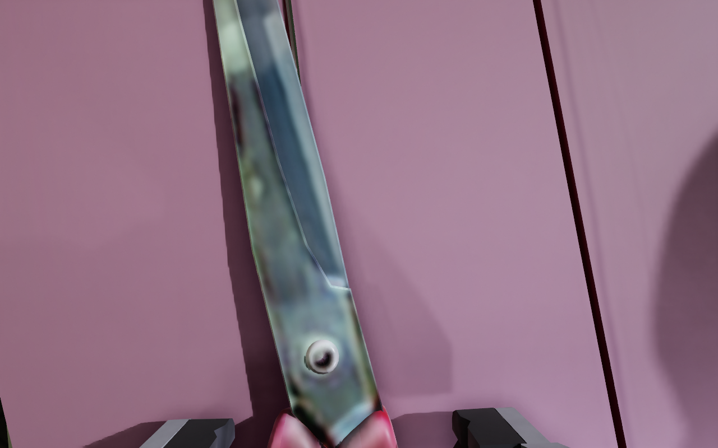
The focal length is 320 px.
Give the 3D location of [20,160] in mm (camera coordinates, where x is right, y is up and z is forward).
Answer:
(-85, 16, 81)

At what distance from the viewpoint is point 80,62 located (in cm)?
8.3

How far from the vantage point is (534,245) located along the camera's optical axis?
3.51 inches

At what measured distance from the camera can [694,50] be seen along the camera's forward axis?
0.096m

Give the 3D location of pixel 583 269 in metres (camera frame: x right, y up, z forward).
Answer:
(0.065, -0.013, 0.093)

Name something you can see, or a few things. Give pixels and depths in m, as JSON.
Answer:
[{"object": "red handled scissors", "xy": [313, 369], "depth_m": 0.076}]

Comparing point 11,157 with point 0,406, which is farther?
point 0,406

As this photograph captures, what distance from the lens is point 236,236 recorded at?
0.277 ft

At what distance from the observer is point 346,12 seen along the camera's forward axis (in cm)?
9.0

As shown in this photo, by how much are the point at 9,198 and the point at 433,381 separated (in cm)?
11.8

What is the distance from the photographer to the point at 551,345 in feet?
0.288

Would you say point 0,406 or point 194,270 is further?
point 0,406

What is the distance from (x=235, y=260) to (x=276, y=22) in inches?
2.57

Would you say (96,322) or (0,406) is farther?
(0,406)

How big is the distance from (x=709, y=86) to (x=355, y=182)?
110mm

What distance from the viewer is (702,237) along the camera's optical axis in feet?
0.304

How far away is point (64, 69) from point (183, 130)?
3.3cm

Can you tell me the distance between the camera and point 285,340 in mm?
77
